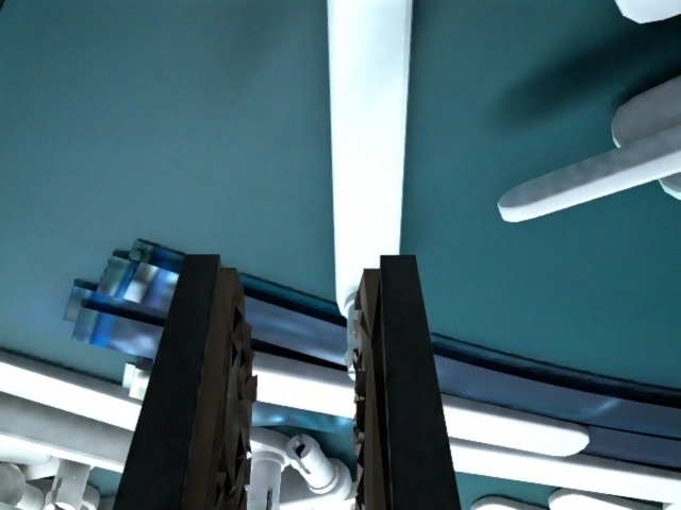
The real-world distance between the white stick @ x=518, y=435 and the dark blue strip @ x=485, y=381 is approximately 2.2 cm.
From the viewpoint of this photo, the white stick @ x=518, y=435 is 20.4 cm away.
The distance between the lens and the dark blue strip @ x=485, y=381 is 19.3 cm.
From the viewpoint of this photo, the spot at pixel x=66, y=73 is 13.4 cm away.
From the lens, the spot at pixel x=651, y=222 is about 15.8 cm away.
